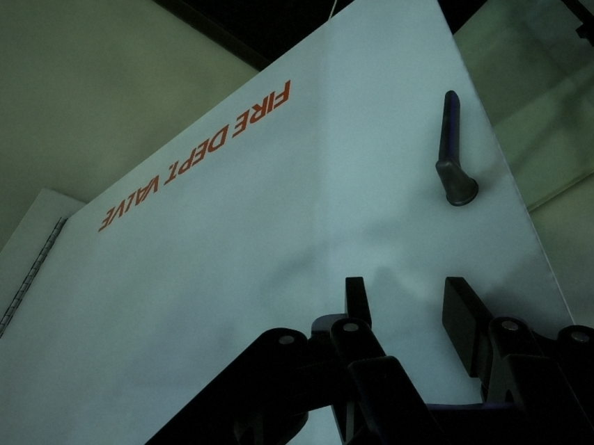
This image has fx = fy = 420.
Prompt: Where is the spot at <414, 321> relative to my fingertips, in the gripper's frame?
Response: 0.8 centimeters to the right, then 1.7 centimeters down, then 0.9 centimeters forward.

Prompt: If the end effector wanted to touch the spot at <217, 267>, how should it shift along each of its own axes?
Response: 11.3 centimeters to the left, then 4.2 centimeters down, then 14.2 centimeters forward.

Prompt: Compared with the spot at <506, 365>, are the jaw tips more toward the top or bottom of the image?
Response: Top.

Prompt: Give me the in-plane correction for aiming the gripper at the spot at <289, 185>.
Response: 5.9 centimeters to the left, then 1.6 centimeters up.

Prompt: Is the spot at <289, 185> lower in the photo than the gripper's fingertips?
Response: No.

